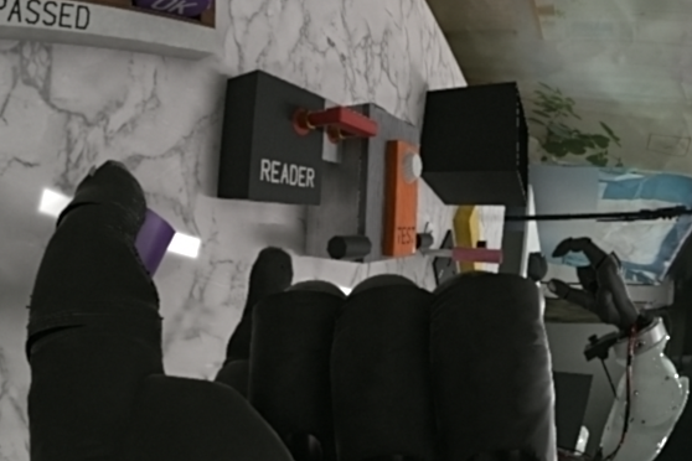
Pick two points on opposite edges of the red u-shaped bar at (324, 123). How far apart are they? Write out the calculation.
Actual size ≈ 5.3 cm
Opposite edges: (298, 125), (370, 120)
Apparent size = √((370 − 298)² + (125 − 120)²) = 72 px
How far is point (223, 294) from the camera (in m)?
0.26
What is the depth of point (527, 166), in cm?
55.5
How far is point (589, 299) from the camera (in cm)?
38.7
